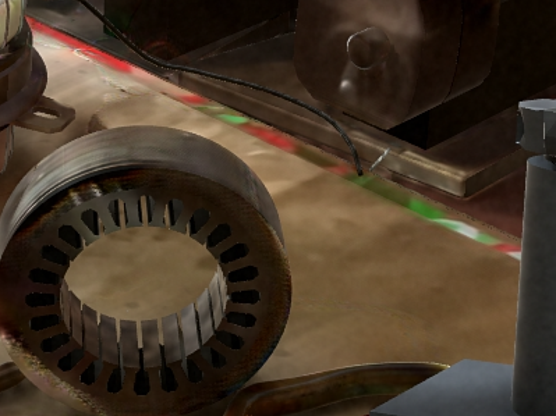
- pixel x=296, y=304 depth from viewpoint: 31.3 in.
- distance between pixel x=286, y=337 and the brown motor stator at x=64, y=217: 4.8 in.
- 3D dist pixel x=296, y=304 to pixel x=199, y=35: 15.5 in.
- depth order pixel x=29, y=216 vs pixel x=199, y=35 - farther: Pixel x=199, y=35.
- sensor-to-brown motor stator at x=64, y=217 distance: 26.9 in.
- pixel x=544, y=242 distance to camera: 17.5 in.
